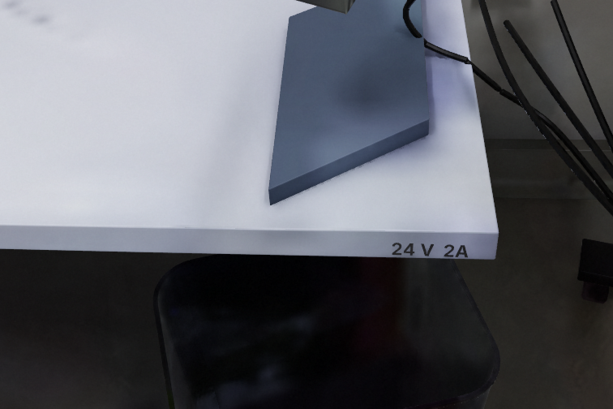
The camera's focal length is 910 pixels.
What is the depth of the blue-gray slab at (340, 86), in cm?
66.9
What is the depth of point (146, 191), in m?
0.638
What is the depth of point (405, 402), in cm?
122.2
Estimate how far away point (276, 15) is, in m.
0.787
